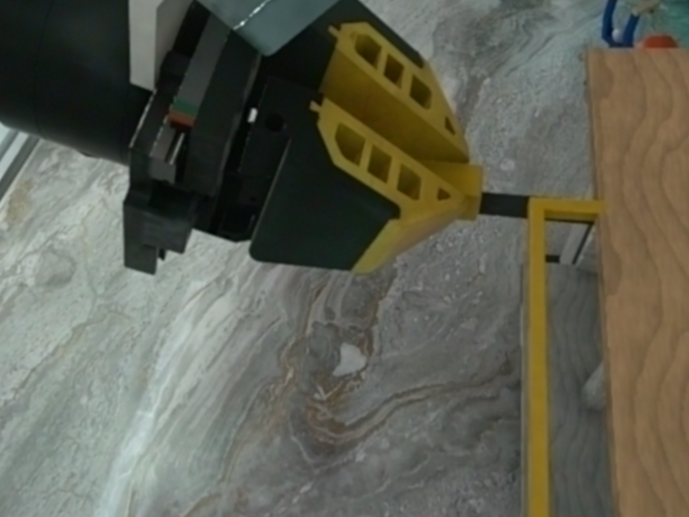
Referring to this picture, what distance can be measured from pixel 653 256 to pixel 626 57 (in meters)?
0.07

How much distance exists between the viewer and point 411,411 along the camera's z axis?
1.120ft

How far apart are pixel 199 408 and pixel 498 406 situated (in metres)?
0.17

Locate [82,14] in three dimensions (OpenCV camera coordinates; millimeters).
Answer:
(-69, -64, 158)

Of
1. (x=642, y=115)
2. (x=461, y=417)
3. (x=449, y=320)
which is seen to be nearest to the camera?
(x=642, y=115)

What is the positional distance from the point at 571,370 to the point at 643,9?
0.822ft

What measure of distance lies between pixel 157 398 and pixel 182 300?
6.7 cm

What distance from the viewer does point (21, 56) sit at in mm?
157

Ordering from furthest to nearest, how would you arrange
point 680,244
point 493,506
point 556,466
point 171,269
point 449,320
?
point 171,269
point 449,320
point 493,506
point 556,466
point 680,244

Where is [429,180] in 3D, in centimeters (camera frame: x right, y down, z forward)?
(2.6, -2.4, 18.8)

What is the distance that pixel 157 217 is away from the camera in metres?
0.16

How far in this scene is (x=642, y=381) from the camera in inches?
5.18

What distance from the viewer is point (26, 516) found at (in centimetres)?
33.0

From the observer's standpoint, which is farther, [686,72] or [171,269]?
[171,269]

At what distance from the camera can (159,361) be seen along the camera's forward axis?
1.224 feet

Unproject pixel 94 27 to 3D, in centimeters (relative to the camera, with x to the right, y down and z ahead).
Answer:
(-6.6, -6.0, 15.8)

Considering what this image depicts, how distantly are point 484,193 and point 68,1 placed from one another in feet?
0.46

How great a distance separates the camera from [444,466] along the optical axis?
324 millimetres

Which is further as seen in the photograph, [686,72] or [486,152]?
[486,152]

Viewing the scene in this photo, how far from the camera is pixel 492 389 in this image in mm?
344

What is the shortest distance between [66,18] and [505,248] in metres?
0.30

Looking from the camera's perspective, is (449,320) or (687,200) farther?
(449,320)

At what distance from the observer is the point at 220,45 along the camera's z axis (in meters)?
0.16
